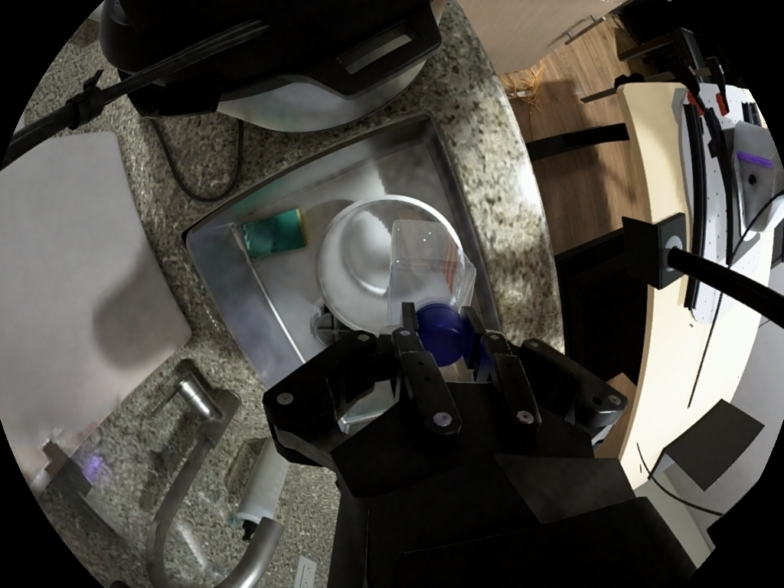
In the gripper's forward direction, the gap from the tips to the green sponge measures 30.8 centimetres.
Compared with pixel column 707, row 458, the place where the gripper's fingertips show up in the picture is higher.
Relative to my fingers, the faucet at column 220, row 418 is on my left.
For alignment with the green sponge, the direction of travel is left.
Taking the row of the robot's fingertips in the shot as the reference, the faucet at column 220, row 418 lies below it.
